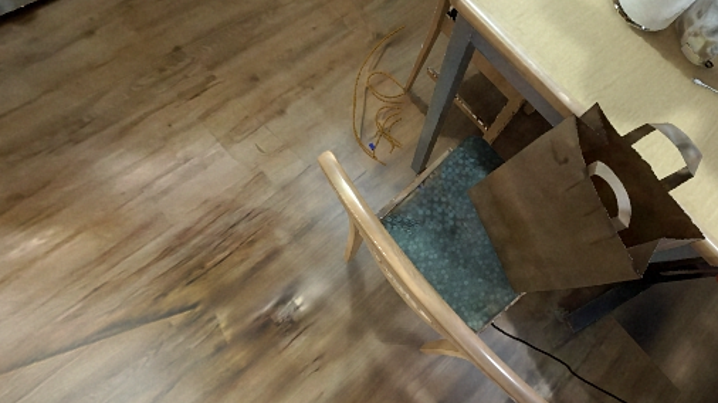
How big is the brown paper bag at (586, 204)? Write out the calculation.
Physical span ~ 44.4 cm
Edge pixels: (493, 248), (700, 151)
Apparent span = sqrt((700 - 493)**2 + (248 - 151)**2) = 229 px
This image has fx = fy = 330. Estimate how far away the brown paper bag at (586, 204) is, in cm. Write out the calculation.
Depth = focal length * physical span / apparent span = 330 * 44.4 / 229 = 64.0 cm
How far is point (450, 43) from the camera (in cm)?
79.9
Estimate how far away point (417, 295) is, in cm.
41.1
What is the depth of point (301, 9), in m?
1.516
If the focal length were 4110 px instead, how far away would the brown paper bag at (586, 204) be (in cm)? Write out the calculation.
Depth = focal length * physical span / apparent span = 4110 * 44.4 / 229 = 796.9 cm
